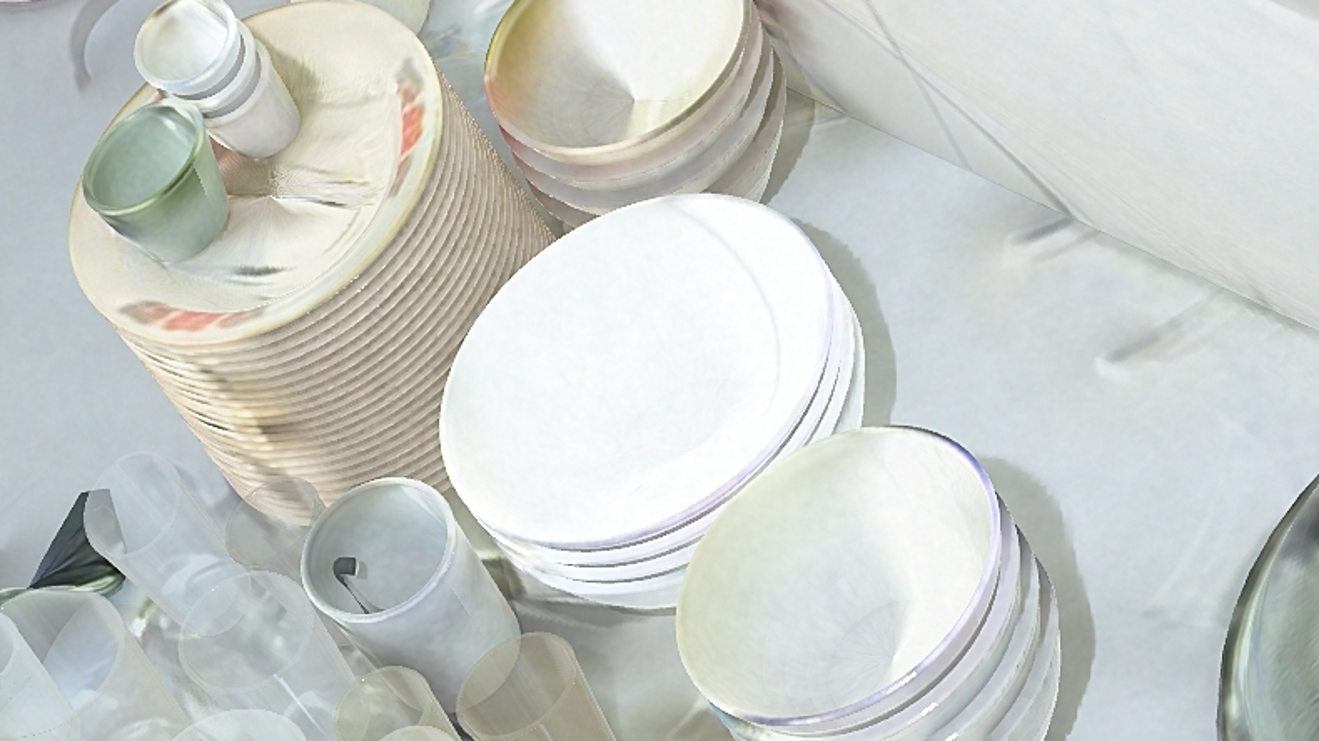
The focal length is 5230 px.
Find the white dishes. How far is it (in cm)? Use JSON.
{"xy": [723, 306], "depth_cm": 250.7}
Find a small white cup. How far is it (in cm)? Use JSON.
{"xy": [184, 42], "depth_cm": 253.1}
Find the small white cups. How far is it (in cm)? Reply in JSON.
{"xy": [249, 127], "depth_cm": 251.9}
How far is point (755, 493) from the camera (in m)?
2.322
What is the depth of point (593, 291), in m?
2.515
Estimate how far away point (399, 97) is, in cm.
250.5
